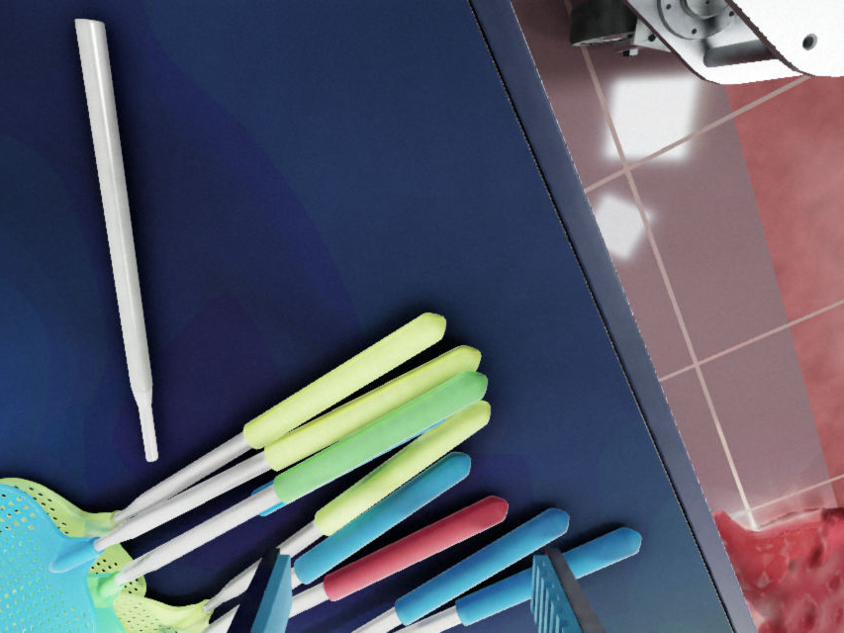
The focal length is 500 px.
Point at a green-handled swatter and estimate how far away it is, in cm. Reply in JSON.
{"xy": [399, 419], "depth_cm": 19.0}
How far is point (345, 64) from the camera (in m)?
0.16
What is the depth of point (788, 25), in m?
0.42
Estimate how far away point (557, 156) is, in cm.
17.6
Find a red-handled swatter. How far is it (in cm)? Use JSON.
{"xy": [494, 511], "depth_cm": 22.2}
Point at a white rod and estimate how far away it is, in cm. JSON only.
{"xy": [95, 49], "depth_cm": 15.6}
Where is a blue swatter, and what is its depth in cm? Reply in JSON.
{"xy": [471, 613], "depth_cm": 24.5}
